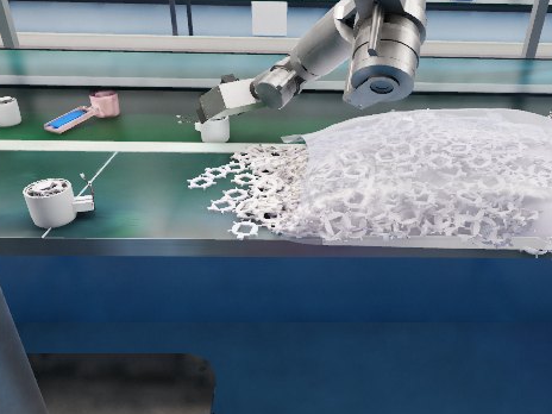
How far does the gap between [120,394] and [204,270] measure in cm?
100.6

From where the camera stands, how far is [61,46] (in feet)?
6.243

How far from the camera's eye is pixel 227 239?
0.665 metres

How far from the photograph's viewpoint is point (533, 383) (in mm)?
1351

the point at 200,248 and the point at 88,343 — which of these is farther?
the point at 88,343

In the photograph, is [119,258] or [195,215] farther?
[119,258]

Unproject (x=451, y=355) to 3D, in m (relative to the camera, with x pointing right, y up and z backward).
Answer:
(0.568, -0.479, -1.457)

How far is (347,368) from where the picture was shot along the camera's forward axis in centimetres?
142.3

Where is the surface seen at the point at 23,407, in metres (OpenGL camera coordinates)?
(-0.314, -0.250, -0.596)

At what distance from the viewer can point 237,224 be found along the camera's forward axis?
2.276ft

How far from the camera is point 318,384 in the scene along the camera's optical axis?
4.499 ft

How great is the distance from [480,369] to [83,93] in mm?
1443

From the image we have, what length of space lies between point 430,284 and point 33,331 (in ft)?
4.669

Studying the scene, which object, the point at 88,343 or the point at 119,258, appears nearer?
the point at 88,343

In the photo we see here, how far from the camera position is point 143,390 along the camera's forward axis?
0.876m

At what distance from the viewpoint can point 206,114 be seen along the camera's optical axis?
87.1 centimetres

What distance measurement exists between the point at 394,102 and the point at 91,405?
1.021 metres
